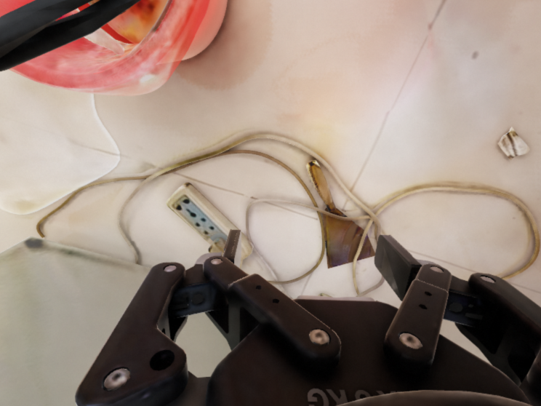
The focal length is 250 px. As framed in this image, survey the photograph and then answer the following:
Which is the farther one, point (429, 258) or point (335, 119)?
point (429, 258)

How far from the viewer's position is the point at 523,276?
1.434 ft

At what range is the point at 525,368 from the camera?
0.09m

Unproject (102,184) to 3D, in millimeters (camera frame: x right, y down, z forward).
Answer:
(-306, -34, 454)

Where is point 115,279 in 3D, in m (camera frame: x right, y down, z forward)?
(-0.267, 0.131, 0.425)

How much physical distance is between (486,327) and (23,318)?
49.5cm

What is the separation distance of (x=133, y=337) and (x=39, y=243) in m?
0.55

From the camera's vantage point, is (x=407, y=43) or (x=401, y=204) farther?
(x=401, y=204)

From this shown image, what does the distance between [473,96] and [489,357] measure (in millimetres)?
363

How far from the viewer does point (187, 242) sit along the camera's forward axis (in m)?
0.49

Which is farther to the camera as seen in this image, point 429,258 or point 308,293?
point 308,293

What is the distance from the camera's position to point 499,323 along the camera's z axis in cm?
10.3

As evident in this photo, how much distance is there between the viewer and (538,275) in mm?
433

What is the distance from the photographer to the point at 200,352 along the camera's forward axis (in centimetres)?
36.4

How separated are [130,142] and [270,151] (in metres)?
0.23

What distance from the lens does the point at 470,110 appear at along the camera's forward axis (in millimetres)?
342

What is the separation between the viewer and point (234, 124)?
0.38 meters
